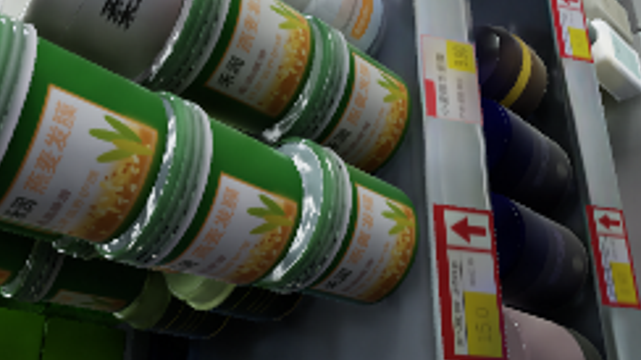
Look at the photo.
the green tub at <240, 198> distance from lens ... 34.4 cm
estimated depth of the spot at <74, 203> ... 30.0 cm
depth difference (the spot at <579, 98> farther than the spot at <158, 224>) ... 41.0 cm
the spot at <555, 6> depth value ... 78.0 cm
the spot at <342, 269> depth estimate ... 39.0 cm
